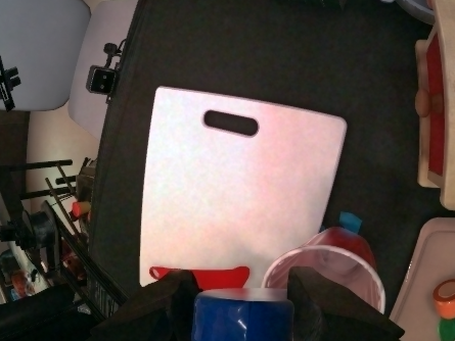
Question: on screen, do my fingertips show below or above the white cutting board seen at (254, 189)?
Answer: Below

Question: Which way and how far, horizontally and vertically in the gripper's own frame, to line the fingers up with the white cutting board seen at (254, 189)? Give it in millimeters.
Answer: Right 10 millimeters; down 37 millimeters

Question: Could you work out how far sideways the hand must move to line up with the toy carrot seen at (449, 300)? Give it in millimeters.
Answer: Right 203 millimeters

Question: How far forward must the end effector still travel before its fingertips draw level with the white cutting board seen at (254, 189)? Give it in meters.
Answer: 0.228 meters

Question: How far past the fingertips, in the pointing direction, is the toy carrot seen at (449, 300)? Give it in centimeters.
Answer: 8.1 centimeters

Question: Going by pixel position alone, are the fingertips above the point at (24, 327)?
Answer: Yes

